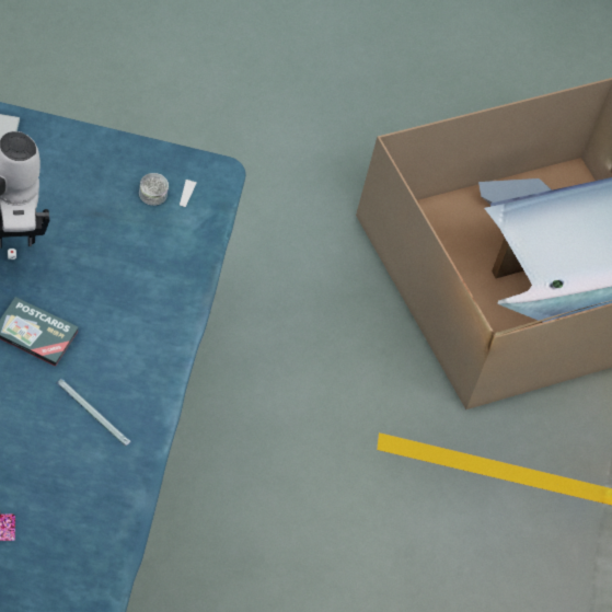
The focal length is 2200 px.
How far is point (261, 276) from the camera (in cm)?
540.8
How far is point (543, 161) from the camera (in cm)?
564.0
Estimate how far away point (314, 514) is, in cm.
508.4
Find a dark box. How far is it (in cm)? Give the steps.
Position in the image: (49, 332)
Edges: (2, 315), (67, 347)
Apparent size = √((67 - 2)² + (347 - 315)²) = 72 px
True size ≈ 14.8 cm
Distance from the camera = focal length × true size / apparent size = 2200 × 14.8 / 72 = 452.2 cm
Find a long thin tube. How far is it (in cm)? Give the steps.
Position in the image: (125, 439)
Edges: (58, 379), (127, 443)
Apparent size = √((127 - 58)² + (443 - 379)²) = 94 px
True size ≈ 19.6 cm
Distance from the camera = focal length × true size / apparent size = 2200 × 19.6 / 94 = 458.7 cm
